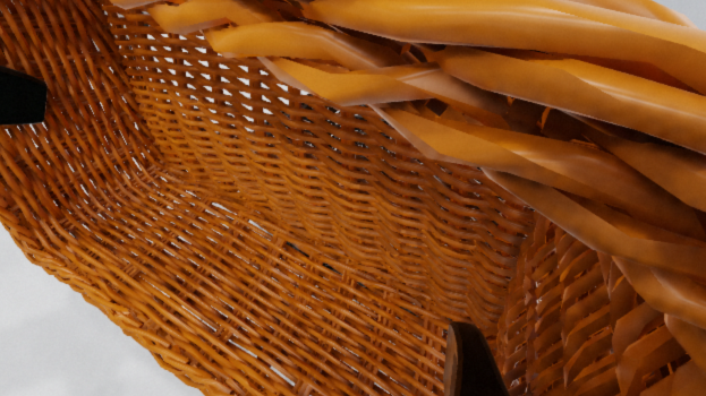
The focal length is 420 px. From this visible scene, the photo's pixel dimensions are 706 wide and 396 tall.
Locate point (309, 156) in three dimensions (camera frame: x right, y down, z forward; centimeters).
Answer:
(-1.9, -1.9, 18.9)

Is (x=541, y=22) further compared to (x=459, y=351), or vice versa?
(x=459, y=351)

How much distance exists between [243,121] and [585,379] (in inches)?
6.47

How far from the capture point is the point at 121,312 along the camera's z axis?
22.7cm

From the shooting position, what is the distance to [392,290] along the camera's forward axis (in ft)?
0.664

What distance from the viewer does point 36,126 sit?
9.03 inches

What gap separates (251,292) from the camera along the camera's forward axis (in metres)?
0.224

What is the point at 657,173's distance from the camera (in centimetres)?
2.5

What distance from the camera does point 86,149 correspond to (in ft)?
0.811

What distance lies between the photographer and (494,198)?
0.134 meters

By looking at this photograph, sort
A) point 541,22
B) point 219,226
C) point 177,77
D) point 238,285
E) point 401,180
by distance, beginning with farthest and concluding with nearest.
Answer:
point 219,226, point 238,285, point 177,77, point 401,180, point 541,22

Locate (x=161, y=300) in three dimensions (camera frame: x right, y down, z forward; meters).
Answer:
(-0.103, 0.055, 0.235)

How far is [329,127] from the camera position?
16.3cm

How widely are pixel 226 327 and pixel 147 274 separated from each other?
6.0 centimetres

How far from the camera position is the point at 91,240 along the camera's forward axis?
0.841 ft

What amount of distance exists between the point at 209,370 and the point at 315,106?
135mm

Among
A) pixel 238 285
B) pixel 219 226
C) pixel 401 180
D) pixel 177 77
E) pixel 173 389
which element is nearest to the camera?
pixel 401 180

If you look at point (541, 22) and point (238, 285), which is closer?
point (541, 22)

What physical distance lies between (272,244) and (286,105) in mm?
89

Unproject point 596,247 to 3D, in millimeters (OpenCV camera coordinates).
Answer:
(17, 3, 29)

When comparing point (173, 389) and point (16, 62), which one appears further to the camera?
point (173, 389)

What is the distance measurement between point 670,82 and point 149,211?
0.278 meters

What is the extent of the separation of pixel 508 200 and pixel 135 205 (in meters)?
0.229
